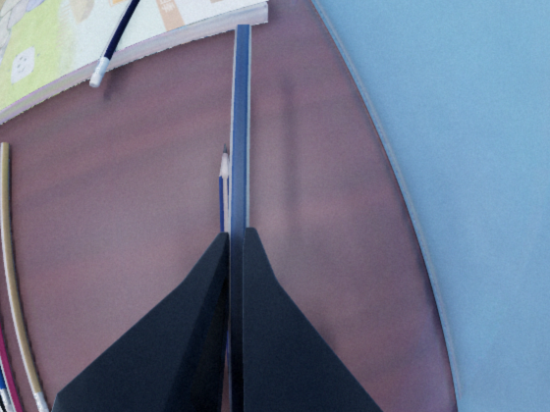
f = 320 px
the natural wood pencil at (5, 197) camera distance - 155mm
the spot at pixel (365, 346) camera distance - 154mm
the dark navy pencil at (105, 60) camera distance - 157mm
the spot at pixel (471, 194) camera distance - 113mm
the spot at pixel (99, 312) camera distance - 151mm
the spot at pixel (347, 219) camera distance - 166mm
